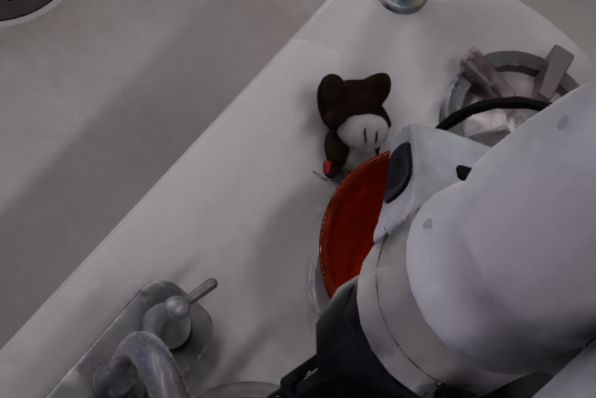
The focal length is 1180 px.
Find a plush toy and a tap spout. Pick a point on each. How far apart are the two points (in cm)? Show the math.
Plush toy: at (347, 106), depth ~ 82.7 cm
Tap spout: at (129, 357), depth ~ 62.5 cm
Offset in the image plane ~ 20.7 cm
Depth offset = 82.7 - 62.5 = 20.2 cm
Total distance = sqrt(offset in the image plane**2 + depth offset**2) = sqrt(20.7**2 + 20.2**2) = 28.9 cm
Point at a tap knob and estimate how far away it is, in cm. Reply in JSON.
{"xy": [177, 324], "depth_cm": 72.5}
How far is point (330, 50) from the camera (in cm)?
87.3
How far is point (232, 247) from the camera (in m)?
0.81
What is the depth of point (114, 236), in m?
0.78
